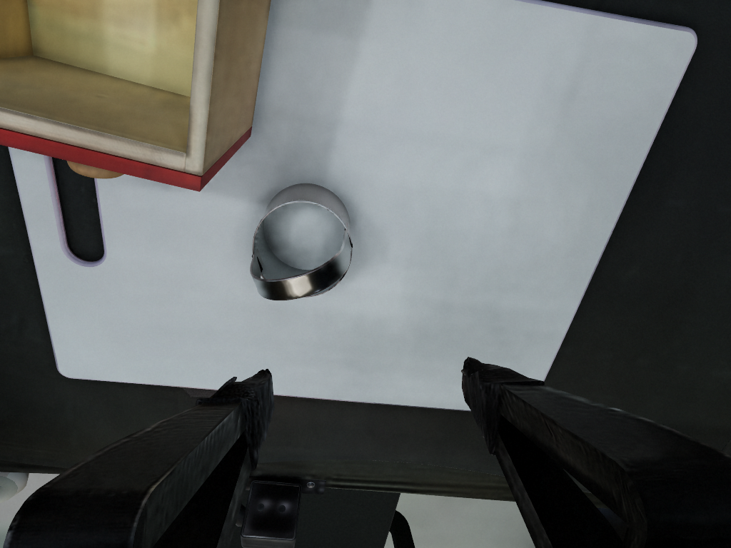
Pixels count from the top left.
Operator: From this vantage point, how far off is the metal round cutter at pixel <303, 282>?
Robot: 19.4 cm
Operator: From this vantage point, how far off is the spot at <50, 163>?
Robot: 23.6 cm
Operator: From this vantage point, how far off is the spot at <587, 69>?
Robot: 22.6 cm
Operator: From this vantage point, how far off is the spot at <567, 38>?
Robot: 21.8 cm
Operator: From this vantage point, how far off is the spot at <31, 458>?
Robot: 34.8 cm
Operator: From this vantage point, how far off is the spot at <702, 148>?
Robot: 25.4 cm
